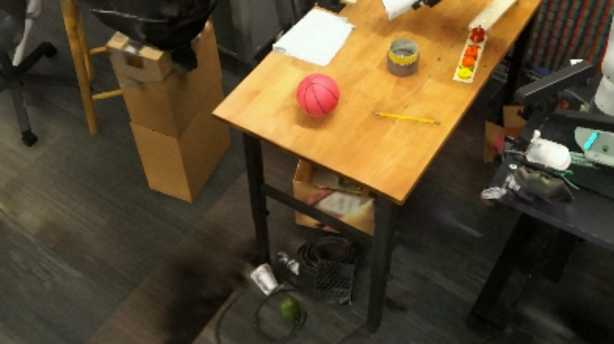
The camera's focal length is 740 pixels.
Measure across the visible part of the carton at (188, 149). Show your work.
Real size ~ 39.1 cm
Edge pixels: (144, 170), (228, 132)
Apparent size = sqrt((228 - 144)**2 + (170 - 132)**2) = 92 px
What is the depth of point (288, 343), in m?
2.553
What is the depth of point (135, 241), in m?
2.869
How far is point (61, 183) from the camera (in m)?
3.080
